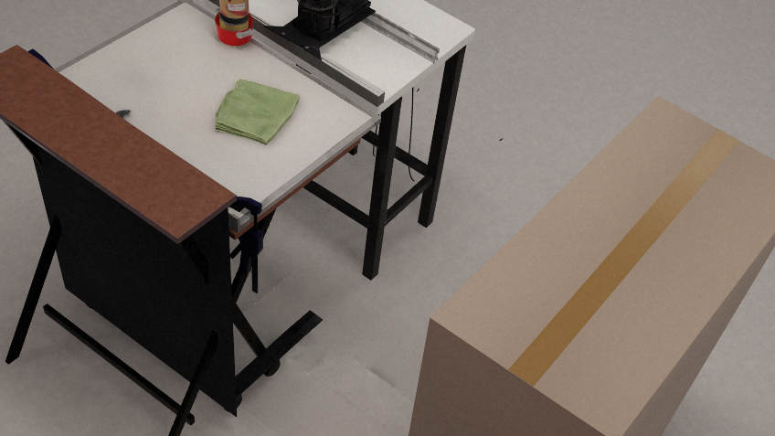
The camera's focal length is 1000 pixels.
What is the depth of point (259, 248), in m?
2.074
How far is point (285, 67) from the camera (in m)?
2.312
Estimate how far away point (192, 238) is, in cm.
199.6
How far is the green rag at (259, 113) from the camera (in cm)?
220.9
